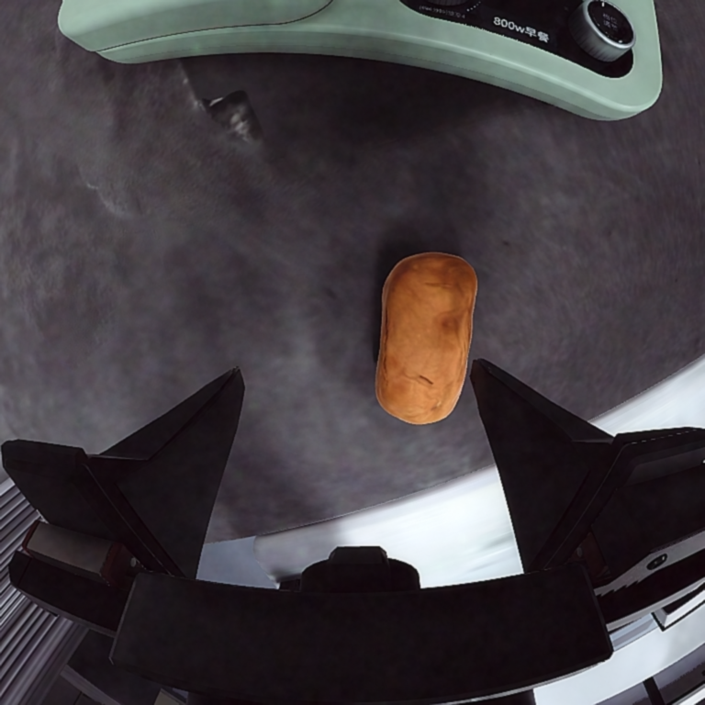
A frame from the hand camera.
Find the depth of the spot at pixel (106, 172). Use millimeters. 201 mm
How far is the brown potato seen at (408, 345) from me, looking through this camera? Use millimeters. 167 mm
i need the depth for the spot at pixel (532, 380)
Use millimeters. 221 mm
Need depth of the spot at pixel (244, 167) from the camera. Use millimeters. 197 mm
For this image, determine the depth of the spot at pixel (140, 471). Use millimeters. 70 mm
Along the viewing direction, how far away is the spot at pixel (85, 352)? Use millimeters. 241 mm
